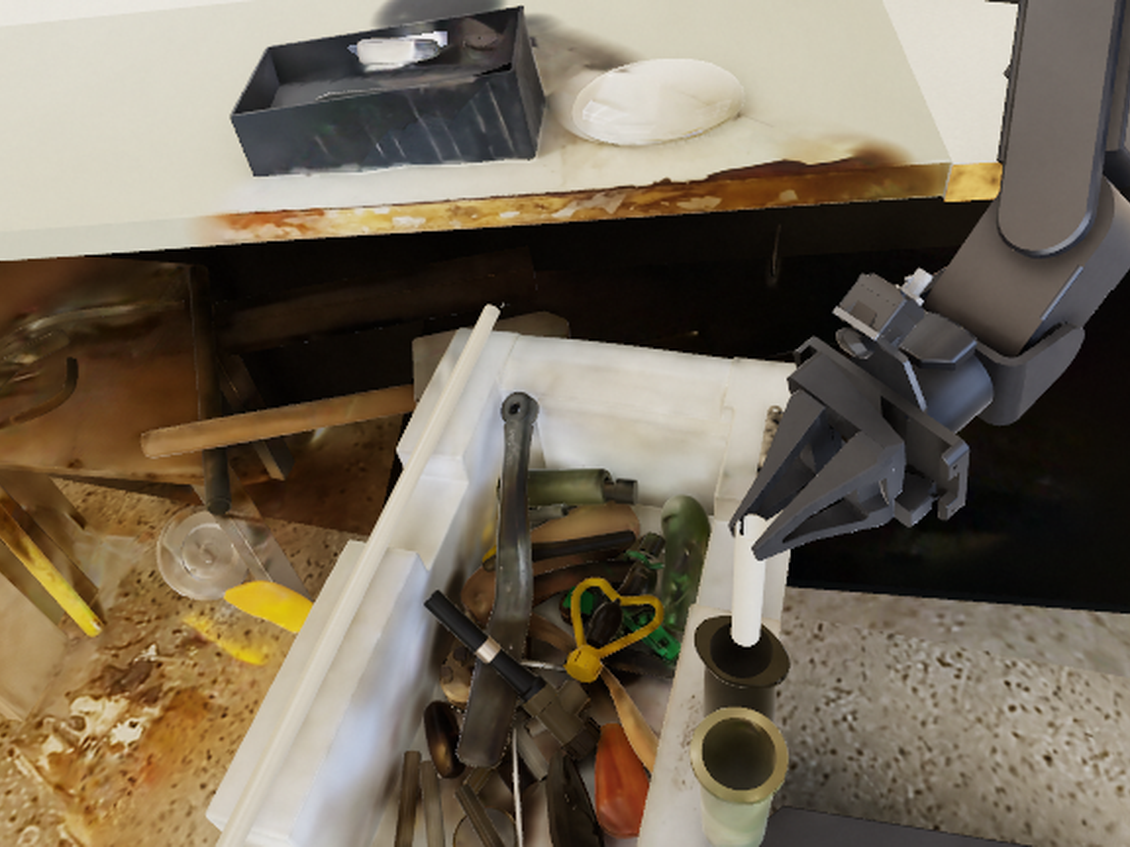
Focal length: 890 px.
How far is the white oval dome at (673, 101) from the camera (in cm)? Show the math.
True size ≈ 13.2 cm
Edge pixels: (575, 101), (743, 101)
Size in pixels = 743 - 575 = 168 px
Distance from the camera = focal length × true size / size in pixels = 890 × 13.2 / 168 = 69.9 cm
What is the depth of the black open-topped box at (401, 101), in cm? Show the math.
True size ≈ 24.9 cm
Edge pixels: (233, 127), (541, 80)
Size in pixels = √((541 - 233)² + (127 - 80)²) = 312 px
Distance from the camera = focal length × true size / size in pixels = 890 × 24.9 / 312 = 71.0 cm
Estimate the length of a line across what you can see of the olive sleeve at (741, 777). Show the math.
True size ≈ 4.6 cm
Edge pixels: (696, 777), (784, 777)
Size in pixels = 784 - 696 = 88 px
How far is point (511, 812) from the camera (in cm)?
73.8
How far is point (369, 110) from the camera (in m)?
0.701
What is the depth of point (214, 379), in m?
1.195
